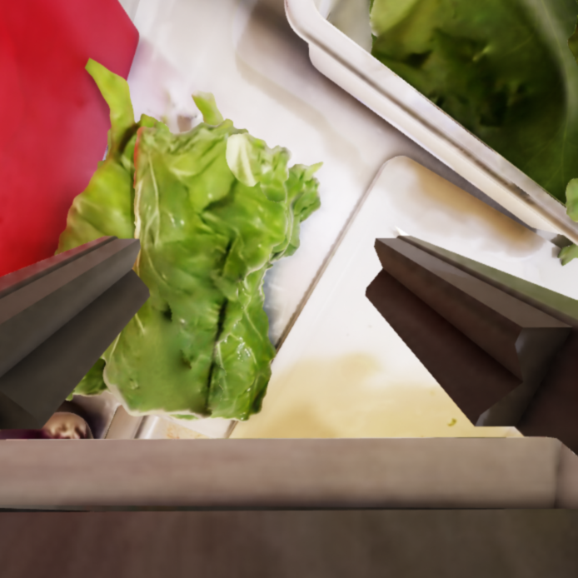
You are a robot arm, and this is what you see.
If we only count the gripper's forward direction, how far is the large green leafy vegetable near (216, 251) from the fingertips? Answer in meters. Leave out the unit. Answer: 0.071
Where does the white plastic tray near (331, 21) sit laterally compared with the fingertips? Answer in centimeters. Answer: 5.8 right
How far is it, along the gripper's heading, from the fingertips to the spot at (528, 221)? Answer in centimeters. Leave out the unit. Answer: 12.9
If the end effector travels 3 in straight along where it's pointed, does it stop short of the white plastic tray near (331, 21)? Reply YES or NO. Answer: YES.
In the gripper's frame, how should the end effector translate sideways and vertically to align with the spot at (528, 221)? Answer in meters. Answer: 0.237 right, 0.011 down
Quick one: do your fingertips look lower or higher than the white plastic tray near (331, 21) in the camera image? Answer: Lower.
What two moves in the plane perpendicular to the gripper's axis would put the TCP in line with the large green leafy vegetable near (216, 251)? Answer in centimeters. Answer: 2.7 left, 2.0 down
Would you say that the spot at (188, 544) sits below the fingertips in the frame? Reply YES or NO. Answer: YES.
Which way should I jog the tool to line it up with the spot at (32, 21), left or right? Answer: left
